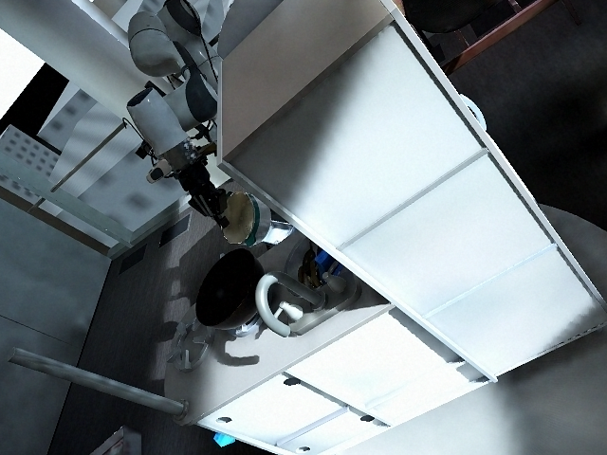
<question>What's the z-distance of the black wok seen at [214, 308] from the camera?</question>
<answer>1.004 metres</answer>
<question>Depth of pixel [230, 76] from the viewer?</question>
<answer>0.695 metres</answer>
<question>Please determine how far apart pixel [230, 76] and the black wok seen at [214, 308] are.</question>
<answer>0.505 metres</answer>
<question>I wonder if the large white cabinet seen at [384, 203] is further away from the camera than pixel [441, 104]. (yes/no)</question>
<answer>yes</answer>
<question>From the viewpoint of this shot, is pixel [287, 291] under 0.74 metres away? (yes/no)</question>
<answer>no</answer>
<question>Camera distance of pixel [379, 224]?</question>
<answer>0.664 metres</answer>
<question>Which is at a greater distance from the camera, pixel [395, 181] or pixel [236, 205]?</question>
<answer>pixel [236, 205]</answer>
